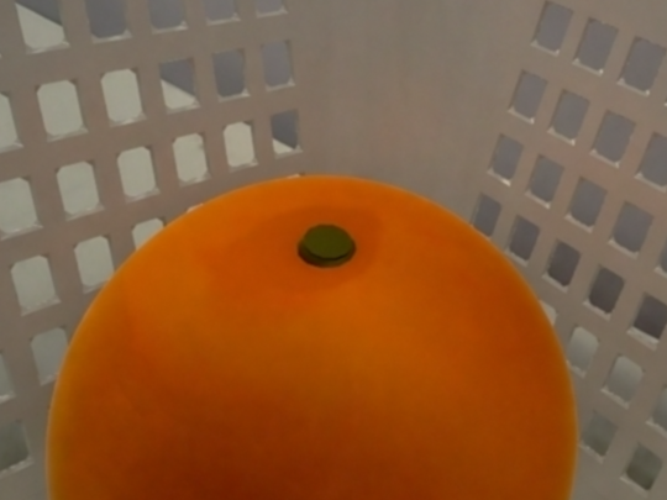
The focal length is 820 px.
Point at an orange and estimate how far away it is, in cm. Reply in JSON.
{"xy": [229, 387], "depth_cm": 9.2}
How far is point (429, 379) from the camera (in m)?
0.096
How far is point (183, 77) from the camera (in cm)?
35.3
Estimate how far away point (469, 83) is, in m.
0.174
